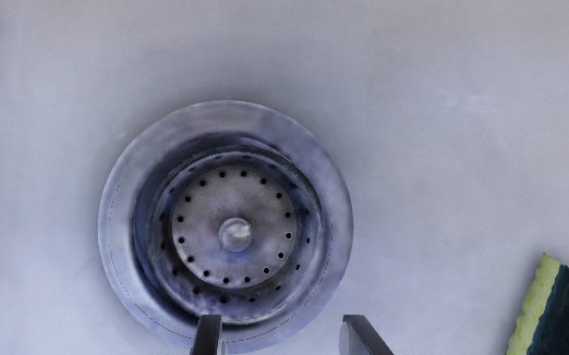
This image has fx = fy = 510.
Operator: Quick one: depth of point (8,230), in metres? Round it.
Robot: 0.21 metres
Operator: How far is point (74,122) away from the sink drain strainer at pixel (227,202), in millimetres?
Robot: 78 millimetres
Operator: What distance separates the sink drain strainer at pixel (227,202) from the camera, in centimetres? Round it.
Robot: 24 centimetres
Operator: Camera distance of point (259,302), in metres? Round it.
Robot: 0.24 metres
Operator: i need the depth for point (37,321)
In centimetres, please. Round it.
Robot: 22 centimetres
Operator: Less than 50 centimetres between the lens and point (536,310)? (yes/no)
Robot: Yes
